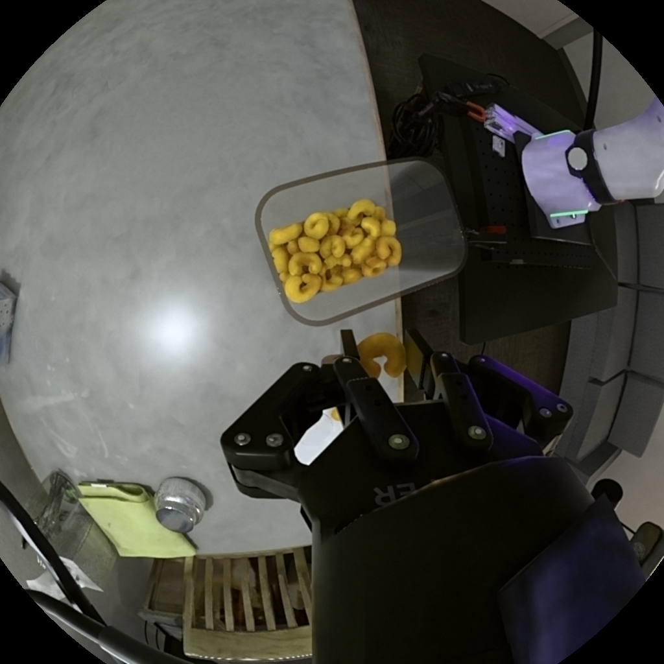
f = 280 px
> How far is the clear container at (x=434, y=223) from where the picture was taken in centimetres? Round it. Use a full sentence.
The estimated depth of the clear container at (x=434, y=223) from the camera is 23 cm.
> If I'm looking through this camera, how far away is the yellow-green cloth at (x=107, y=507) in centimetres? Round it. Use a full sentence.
In this image, the depth of the yellow-green cloth at (x=107, y=507) is roughly 30 cm.
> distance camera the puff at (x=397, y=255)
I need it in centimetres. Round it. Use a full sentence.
The distance from the camera to the puff at (x=397, y=255) is 30 cm.
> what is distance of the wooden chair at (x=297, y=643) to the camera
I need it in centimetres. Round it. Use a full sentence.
In camera coordinates, the wooden chair at (x=297, y=643) has a depth of 40 cm.
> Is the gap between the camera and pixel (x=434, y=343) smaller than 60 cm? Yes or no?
No.
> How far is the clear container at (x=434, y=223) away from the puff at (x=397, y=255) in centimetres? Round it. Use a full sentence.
The puff at (x=397, y=255) lies at a distance from the clear container at (x=434, y=223) of about 7 cm.
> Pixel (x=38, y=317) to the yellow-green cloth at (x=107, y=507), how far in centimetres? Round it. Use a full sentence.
Going straight from pixel (x=38, y=317) to the yellow-green cloth at (x=107, y=507) covers 34 cm.
